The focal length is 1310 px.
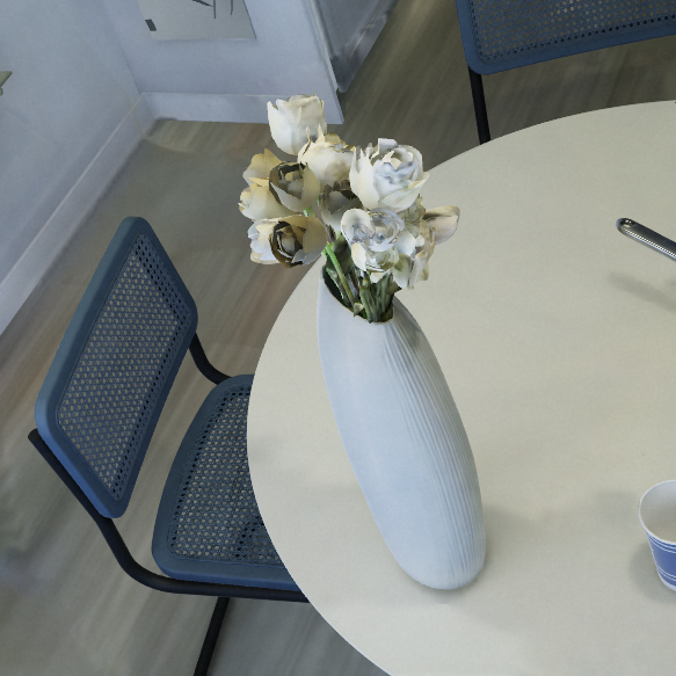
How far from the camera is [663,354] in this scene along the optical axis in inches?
69.48

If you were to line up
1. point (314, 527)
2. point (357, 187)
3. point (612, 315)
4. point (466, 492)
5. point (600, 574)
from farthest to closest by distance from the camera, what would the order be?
point (612, 315) → point (314, 527) → point (600, 574) → point (466, 492) → point (357, 187)

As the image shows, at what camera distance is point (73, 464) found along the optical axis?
1912 millimetres

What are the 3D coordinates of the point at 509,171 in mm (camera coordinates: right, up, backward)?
(276, 269, -2111)

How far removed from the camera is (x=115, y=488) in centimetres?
201.1

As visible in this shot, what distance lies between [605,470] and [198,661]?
112.1 cm

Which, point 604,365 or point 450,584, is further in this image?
point 604,365

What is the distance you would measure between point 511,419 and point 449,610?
0.298m

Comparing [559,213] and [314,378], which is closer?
[314,378]

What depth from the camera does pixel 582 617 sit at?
4.983 feet

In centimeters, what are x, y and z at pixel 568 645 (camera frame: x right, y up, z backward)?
(25.9, -34.5, -149.8)

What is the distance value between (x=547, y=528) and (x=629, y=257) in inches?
19.02

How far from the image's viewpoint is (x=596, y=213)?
1.990 metres

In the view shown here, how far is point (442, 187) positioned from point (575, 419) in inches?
21.62

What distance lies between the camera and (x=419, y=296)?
195.6 centimetres

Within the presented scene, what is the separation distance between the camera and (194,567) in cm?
209.9

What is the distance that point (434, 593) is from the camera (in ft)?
5.208
